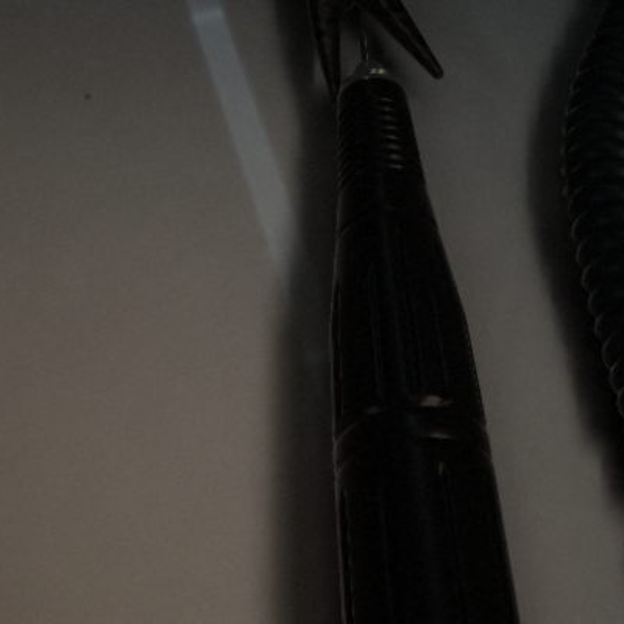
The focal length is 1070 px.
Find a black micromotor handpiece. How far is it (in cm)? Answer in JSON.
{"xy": [395, 484], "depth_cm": 14.0}
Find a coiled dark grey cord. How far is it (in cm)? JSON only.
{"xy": [618, 220], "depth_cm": 17.4}
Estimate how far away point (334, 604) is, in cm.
15.4
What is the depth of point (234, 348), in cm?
17.6
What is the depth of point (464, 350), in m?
0.156
